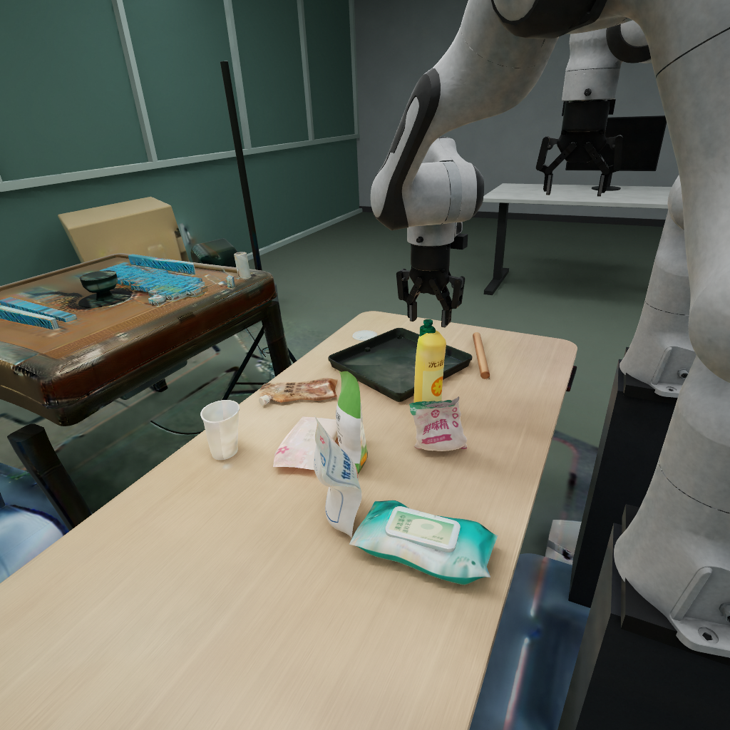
What is the depth value of the white cup seen at (217, 435)? In mm, please.
Answer: 956
Given the teal wipes pack seen at (419, 541) and the yellow bottle seen at (426, 392), return the one closer to the camera.
Answer: teal wipes pack
camera to the brown sauce pouch seen at (299, 390) distance pls
In mm, please.
Answer: 1191
How far off is point (708, 513) from whoever took this picture? In mm, please.
Answer: 445
Is point (420, 387) nearer to the camera than point (698, 586), or the other way round?
Answer: point (698, 586)
For this image, determine the depth of point (697, 581). In mm, please.
Answer: 456
